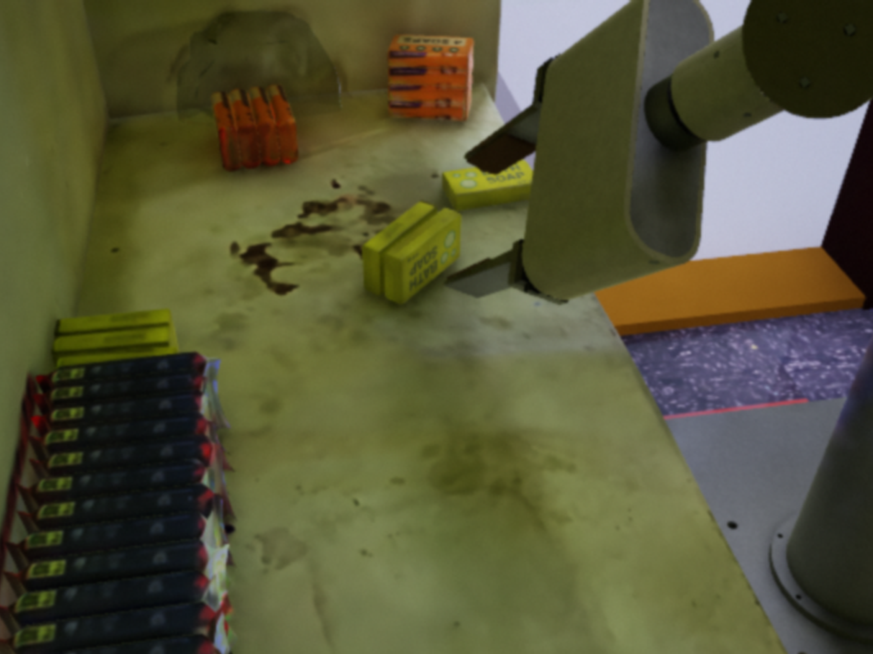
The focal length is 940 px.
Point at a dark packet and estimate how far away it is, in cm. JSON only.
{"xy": [146, 477], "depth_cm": 44.4}
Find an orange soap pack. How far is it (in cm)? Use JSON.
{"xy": [415, 92], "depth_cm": 81.0}
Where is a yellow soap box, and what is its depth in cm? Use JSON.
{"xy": [374, 284], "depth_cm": 63.1}
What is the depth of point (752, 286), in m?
2.13
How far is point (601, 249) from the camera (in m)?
0.45
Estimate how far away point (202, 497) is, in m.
0.43
